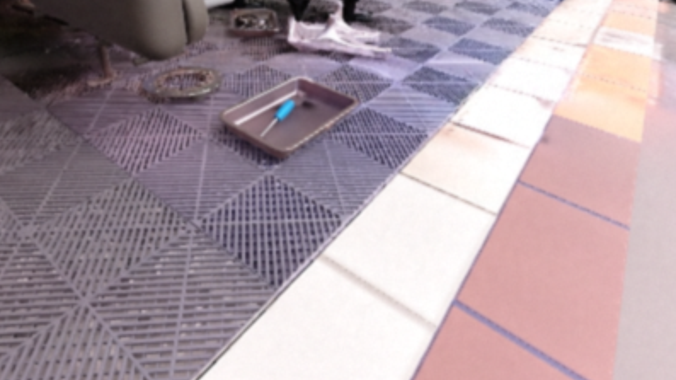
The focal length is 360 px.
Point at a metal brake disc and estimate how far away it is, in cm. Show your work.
Location: (217, 75)
Edge pixels: (143, 87), (224, 77)
Apparent size = sqrt((224 - 143)**2 + (87 - 77)**2) = 82 px
Real size ~ 22.8 cm
Depth = focal length * real size / apparent size = 360 * 22.8 / 82 = 100.1 cm
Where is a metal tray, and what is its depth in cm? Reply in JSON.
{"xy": [315, 109], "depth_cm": 96.7}
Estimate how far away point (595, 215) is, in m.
0.74
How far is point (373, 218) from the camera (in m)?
0.71
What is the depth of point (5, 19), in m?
1.39
